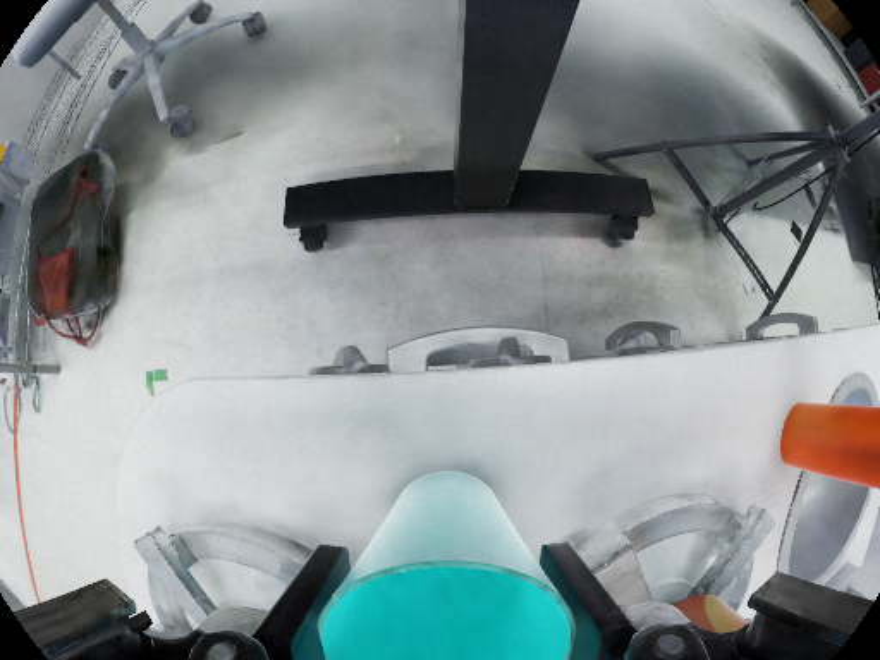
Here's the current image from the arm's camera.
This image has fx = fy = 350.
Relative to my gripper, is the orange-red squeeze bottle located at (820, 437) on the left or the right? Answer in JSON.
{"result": "right"}
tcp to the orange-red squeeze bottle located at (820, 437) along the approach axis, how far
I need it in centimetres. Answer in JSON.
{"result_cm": 1.2}
